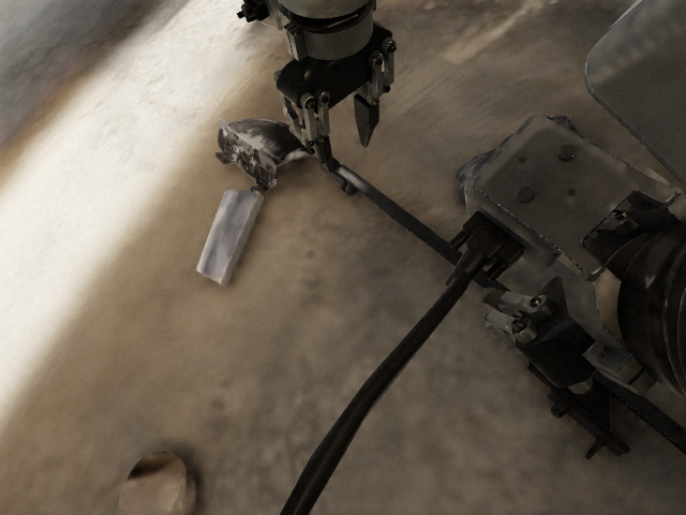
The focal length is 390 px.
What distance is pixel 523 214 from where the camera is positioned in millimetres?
135

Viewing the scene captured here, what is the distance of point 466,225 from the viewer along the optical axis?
5.86 inches

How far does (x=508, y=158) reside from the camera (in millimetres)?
142

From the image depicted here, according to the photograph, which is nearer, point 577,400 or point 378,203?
point 577,400

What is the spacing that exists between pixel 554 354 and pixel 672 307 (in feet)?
0.221

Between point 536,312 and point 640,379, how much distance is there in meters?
0.047

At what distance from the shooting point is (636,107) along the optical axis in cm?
5.4

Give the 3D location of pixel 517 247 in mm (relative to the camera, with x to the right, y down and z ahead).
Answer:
(63, -4, 141)

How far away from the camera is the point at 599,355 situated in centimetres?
13.2

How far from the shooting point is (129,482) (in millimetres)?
353

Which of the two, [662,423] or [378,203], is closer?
[662,423]

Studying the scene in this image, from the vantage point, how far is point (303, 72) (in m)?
0.263

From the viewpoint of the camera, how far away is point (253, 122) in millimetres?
547

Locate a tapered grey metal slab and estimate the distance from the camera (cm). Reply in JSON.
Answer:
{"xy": [223, 265], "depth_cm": 46.4}

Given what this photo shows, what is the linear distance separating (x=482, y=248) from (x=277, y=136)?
1.401 feet

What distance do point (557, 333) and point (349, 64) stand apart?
226mm

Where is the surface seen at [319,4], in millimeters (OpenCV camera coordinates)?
(-13, -137, 211)
